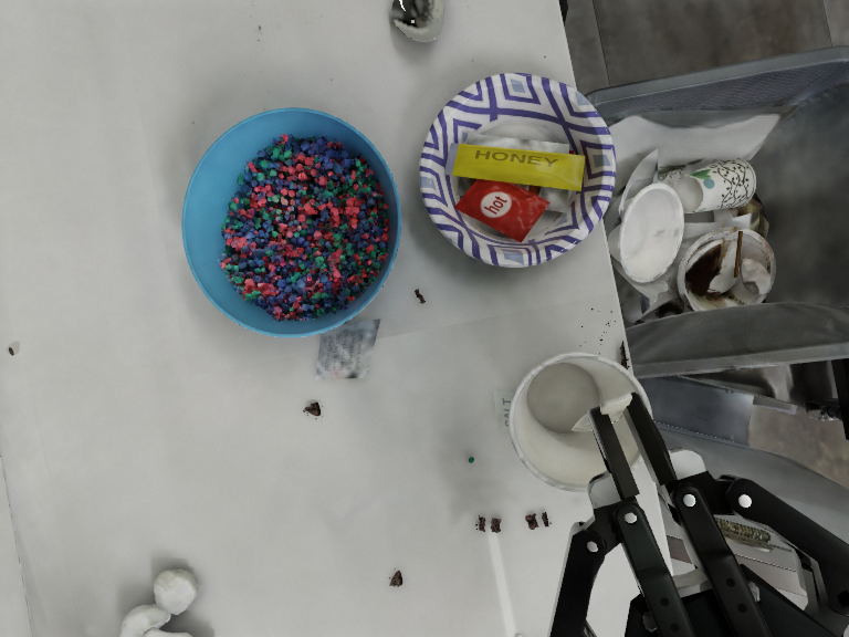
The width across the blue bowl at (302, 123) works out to one hundred seventy-seven millimetres.
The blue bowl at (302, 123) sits four hundred forty-nine millimetres from the camera.
